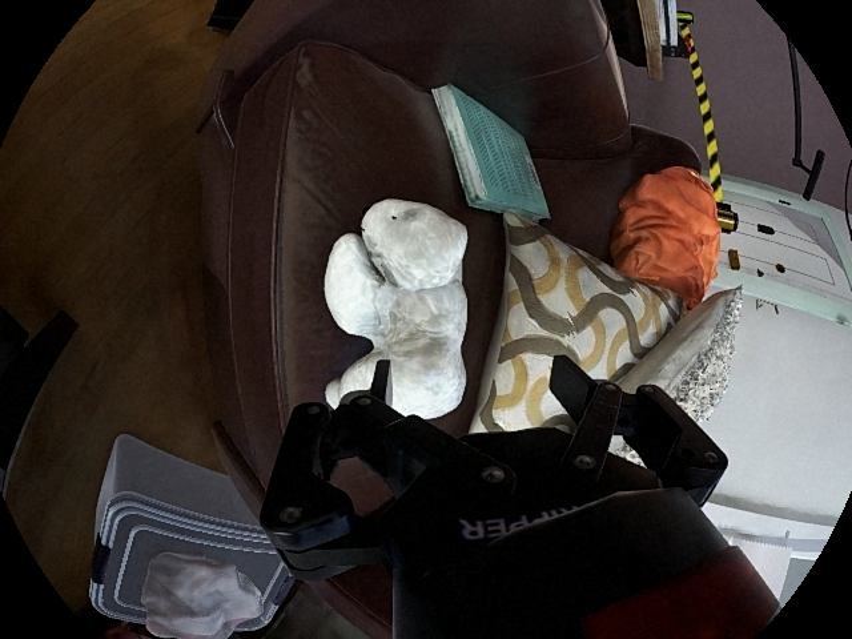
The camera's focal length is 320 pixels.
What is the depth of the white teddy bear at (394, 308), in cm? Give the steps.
Real span ≈ 9.3 cm
Opposite edges: (330, 308), (467, 308)
Apparent span = 467 - 330 = 137 px
Depth = focal length · real span / apparent span = 320 · 9.3 / 137 = 21.7 cm
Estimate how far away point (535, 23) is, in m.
0.18
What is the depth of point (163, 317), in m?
0.47
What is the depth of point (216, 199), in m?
0.37
